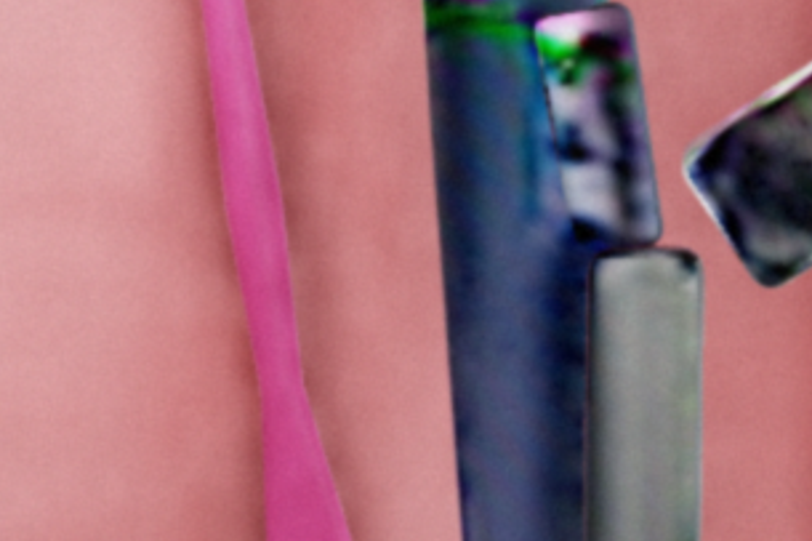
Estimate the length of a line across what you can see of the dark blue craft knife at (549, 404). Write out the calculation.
Physical size ≈ 1.9 cm
Edge pixels: (449, 412), (702, 393)
Apparent size = √((702 − 449)² + (412 − 393)²) = 254 px
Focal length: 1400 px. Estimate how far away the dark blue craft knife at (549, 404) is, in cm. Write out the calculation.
Distance = focal length × physical size ÷ apparent size = 1400 × 1.9 ÷ 254 = 10.5 cm
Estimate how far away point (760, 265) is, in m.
0.106
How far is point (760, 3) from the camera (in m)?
0.148
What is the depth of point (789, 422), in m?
0.161
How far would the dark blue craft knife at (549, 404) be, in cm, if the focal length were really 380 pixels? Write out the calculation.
Distance = focal length × physical size ÷ apparent size = 380 × 1.9 ÷ 254 = 2.8 cm
